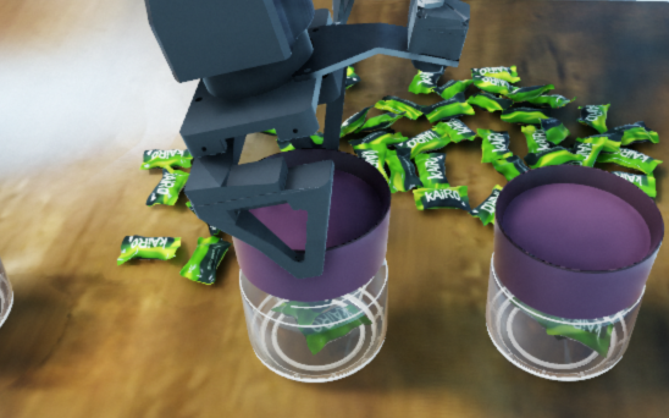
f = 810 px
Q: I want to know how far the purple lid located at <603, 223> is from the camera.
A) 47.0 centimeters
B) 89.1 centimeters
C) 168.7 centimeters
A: A
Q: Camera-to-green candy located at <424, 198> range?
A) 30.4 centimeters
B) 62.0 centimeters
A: B
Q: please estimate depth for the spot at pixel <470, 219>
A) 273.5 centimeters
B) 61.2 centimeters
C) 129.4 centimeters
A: B
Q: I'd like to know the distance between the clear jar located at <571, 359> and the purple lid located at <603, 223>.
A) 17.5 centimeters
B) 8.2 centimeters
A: B
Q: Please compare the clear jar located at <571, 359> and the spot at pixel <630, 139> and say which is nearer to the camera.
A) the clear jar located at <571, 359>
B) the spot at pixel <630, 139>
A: A
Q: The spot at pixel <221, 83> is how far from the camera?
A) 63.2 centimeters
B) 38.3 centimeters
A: B
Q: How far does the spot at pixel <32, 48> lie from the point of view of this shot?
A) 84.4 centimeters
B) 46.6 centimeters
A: A
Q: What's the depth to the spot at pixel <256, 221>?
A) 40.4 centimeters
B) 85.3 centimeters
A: A
